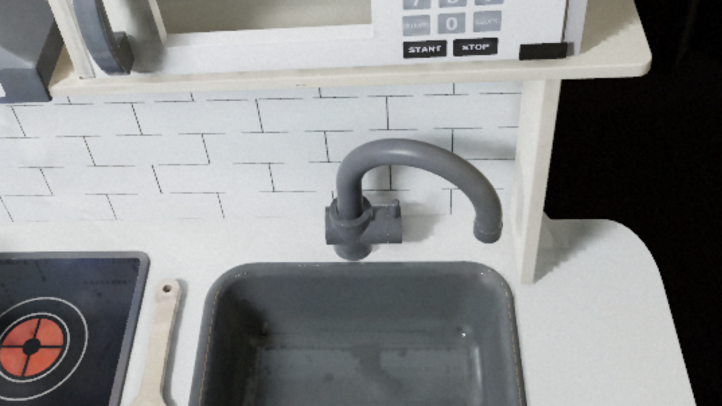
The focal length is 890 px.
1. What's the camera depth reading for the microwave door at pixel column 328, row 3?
48 centimetres.
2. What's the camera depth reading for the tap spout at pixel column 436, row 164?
63 centimetres.
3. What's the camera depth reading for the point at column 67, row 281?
74 centimetres.
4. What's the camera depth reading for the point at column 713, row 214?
143 centimetres.
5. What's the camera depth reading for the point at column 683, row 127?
154 centimetres.
